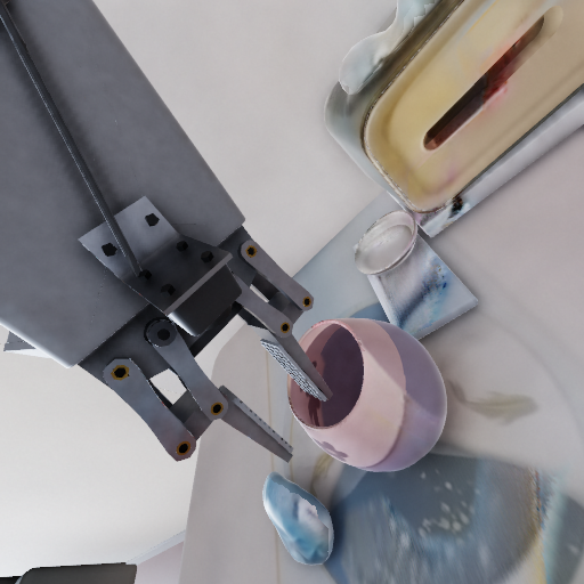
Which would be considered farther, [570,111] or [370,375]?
[570,111]

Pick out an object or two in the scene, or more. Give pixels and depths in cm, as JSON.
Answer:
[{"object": "wrappers", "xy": [354, 72], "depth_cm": 20.3}, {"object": "tissue box", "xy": [347, 116], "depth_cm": 23.3}, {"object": "shallow oval dish", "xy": [400, 229], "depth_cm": 30.0}]

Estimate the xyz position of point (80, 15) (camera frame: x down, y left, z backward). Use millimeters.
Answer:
(-93, 71, -91)

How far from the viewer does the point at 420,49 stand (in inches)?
7.38

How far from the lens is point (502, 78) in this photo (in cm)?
21.3

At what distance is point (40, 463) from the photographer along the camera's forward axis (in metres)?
0.75

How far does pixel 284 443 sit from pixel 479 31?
0.30m

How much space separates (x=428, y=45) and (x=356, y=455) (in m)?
0.27

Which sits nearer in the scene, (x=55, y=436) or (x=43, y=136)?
(x=43, y=136)

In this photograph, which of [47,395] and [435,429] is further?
[47,395]

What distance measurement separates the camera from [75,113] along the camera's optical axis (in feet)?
0.30

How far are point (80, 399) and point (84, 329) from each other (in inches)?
26.75

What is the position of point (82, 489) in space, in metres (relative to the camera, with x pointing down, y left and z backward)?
(0.662, 0.700, -0.904)

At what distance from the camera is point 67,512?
1015 millimetres

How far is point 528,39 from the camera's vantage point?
20.7 cm

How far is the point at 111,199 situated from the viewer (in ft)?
0.32

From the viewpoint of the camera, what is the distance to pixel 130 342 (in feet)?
0.36
